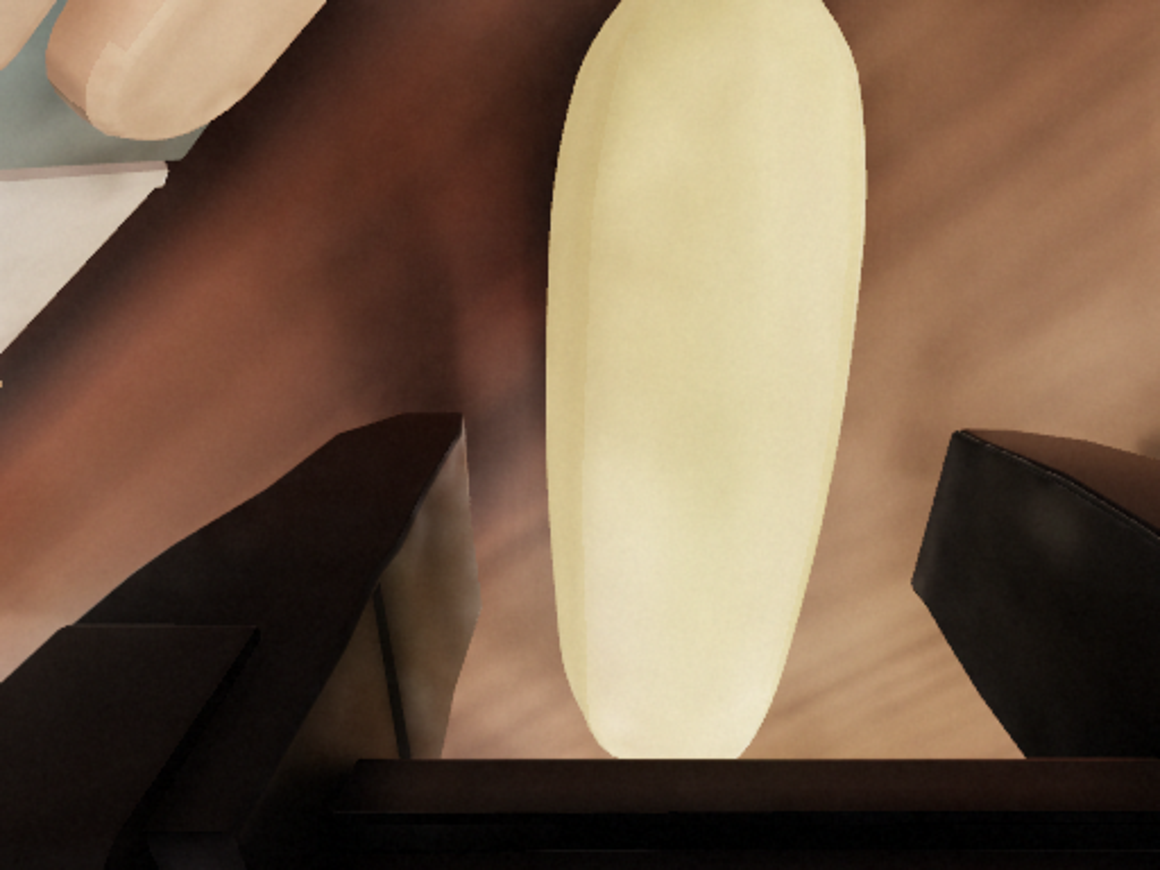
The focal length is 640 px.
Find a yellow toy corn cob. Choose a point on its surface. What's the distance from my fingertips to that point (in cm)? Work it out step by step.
Where the fingertips would meet: at (696, 496), depth: about 7.4 cm
Yellow toy corn cob: at (667, 635), depth: about 6.5 cm
Forward = object depth - fingertip depth = 6.5 - 7.4 = -0.9 cm
Right of the fingertips: about -0.5 cm
Down from the fingertips: about 1.3 cm
Total distance = sqrt(forward^2 + right^2 + down^2) = sqrt((-0.9)^2 + (-0.5)^2 + 1.3^2) = 1.7 cm
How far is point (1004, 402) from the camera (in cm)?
8.3
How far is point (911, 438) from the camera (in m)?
0.09
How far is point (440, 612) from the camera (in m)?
0.06
